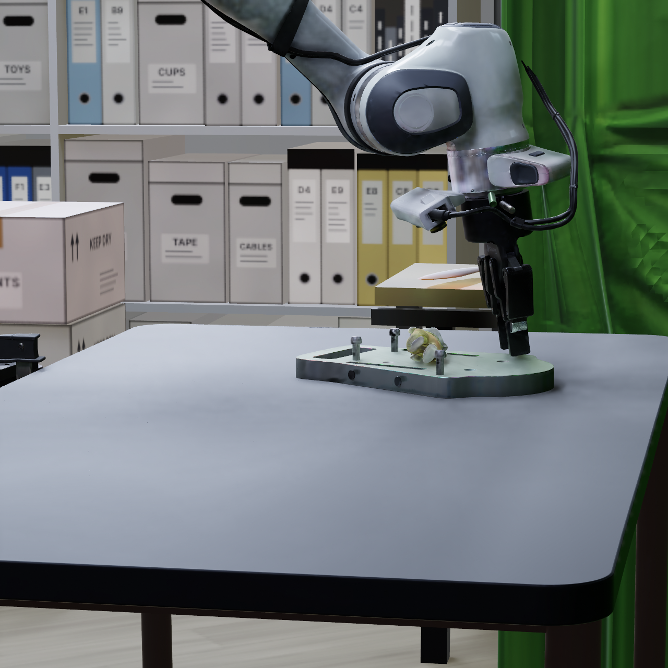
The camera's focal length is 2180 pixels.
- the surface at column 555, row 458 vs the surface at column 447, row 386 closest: The surface at column 555, row 458.
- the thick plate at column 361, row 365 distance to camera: 2.29 m.
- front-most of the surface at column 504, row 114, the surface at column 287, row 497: The surface at column 287, row 497.
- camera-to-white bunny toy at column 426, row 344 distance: 2.29 m.
